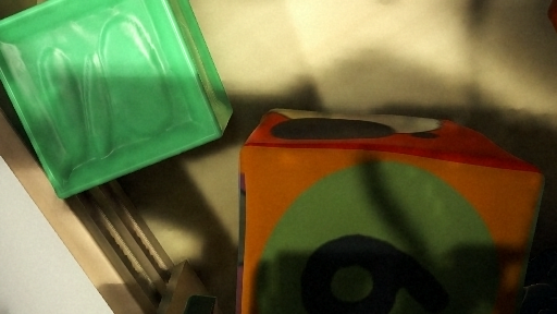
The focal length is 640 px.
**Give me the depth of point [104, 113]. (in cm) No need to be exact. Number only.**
19

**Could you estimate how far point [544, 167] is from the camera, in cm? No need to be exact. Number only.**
25

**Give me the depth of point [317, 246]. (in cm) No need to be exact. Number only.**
17

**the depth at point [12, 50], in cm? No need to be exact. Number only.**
19

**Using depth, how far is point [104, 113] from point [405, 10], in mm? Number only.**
115

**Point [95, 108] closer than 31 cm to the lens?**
yep

